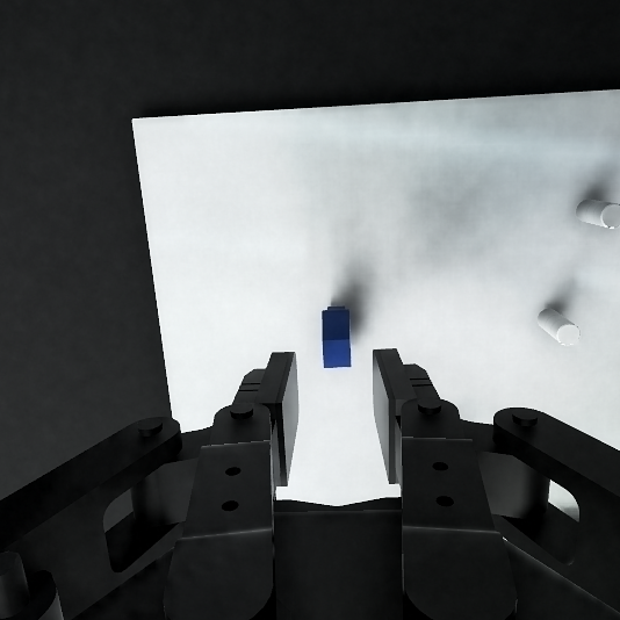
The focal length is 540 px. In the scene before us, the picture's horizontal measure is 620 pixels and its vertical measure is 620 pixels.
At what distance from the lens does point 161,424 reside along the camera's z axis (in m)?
0.112

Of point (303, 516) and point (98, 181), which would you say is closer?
point (303, 516)

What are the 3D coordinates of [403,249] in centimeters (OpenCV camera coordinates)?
(3.3, -2.2, 19.2)

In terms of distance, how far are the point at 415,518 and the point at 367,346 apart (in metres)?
0.130

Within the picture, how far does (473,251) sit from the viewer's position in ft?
0.625

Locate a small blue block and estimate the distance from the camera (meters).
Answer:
(337,350), 0.175 meters

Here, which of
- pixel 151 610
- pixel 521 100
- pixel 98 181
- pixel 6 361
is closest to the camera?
pixel 151 610

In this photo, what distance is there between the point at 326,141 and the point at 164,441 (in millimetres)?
118

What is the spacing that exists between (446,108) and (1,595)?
0.172 meters

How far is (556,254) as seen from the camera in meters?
0.189

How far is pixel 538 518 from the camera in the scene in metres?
0.109

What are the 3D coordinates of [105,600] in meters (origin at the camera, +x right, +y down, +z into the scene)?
(-0.027, 0.038, 0.071)

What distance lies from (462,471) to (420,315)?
11.8 cm

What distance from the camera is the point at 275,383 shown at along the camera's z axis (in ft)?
0.441

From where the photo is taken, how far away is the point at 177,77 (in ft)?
0.614

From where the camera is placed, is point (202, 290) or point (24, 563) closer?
point (24, 563)

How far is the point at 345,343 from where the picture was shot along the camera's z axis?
17.5cm

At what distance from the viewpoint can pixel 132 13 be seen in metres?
0.183
